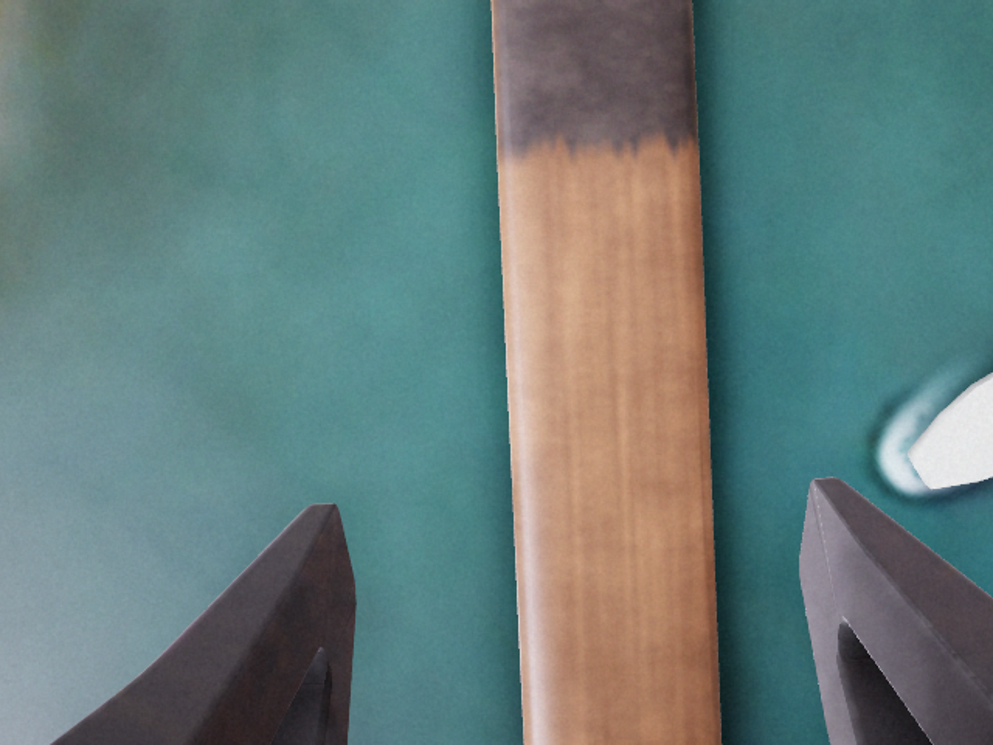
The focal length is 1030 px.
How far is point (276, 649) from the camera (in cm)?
8.4
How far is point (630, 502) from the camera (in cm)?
13.5
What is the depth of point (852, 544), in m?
0.093
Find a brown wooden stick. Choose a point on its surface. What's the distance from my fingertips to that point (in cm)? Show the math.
Where the fingertips would meet: at (576, 533), depth ≈ 11.2 cm
Brown wooden stick: at (587, 365), depth ≈ 13.5 cm
Forward = object depth - fingertip depth = 13.5 - 11.2 = 2.3 cm
Right of the fingertips ≈ 0.2 cm
Down from the fingertips ≈ -1.8 cm
Straight-line distance = sqrt(forward^2 + right^2 + down^2) = sqrt(2.3^2 + 0.2^2 + (-1.8)^2) = 2.9 cm
